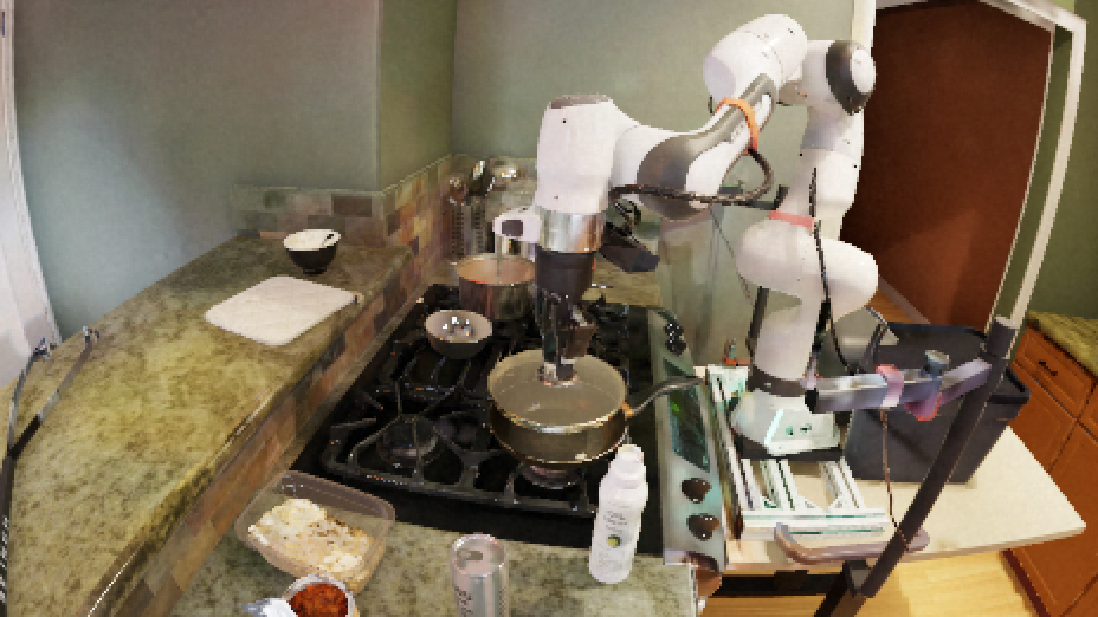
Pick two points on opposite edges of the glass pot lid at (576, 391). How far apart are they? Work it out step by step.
Physical size ≈ 18.9 cm
Edge pixels: (488, 391), (626, 391)
Size in the image = 626 - 488 = 138 px
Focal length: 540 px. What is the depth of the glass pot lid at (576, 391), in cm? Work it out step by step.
Distance = focal length * physical size / size in the image = 540 * 18.9 / 138 = 74.0 cm
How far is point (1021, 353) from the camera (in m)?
1.623
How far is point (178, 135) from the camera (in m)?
1.047
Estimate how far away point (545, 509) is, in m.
0.681
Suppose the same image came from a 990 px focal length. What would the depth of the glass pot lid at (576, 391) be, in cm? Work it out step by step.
Distance = focal length * physical size / size in the image = 990 * 18.9 / 138 = 135.6 cm
